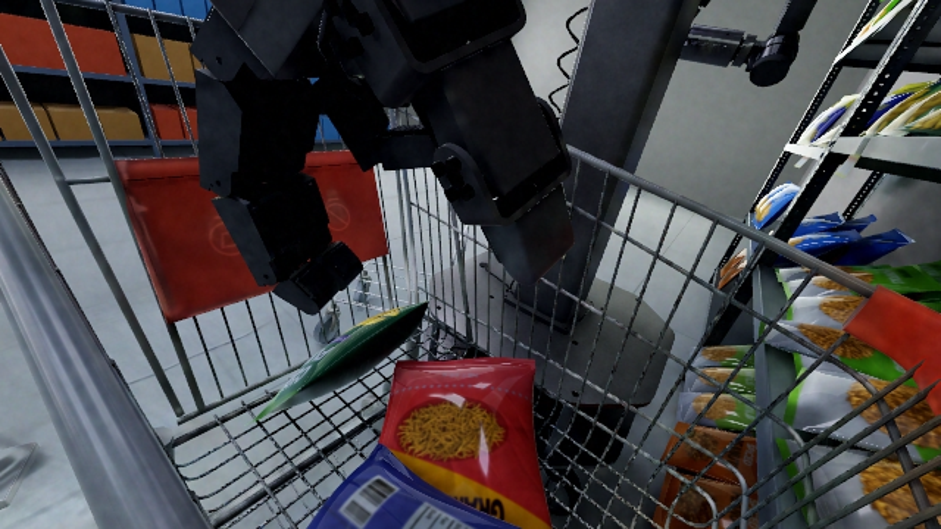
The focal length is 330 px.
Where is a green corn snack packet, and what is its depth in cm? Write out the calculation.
Location: (347, 350)
Endpoints: (326, 346), (351, 383)
Apparent size = √((351 - 326)² + (383 - 346)²) = 45 px
Actual size ≈ 5.3 cm
Distance from the camera = focal length × actual size / apparent size = 330 × 5.3 / 45 = 38.9 cm
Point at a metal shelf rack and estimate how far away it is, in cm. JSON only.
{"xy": [824, 162], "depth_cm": 86.8}
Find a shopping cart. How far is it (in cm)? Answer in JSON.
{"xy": [63, 351], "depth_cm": 5.5}
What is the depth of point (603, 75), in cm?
55.1
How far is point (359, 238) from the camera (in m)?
0.485
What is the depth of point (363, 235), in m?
0.490
